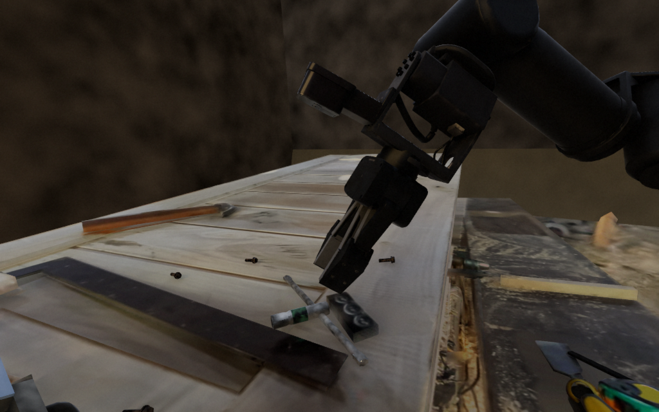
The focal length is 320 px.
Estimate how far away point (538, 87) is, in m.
0.335
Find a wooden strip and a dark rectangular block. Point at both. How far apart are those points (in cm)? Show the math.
Wooden strip: pixel (549, 286), depth ≈ 75.3 cm
Dark rectangular block: pixel (351, 309), depth ≈ 35.2 cm
Difference in the image plane ≈ 49.9 cm
Depth difference = 75.3 − 35.2 = 40.1 cm
Straight-line distance = √(difference in the image plane² + depth difference²) = √(49.9² + 40.1²) = 64.0 cm
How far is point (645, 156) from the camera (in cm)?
34.8
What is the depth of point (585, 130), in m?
0.357
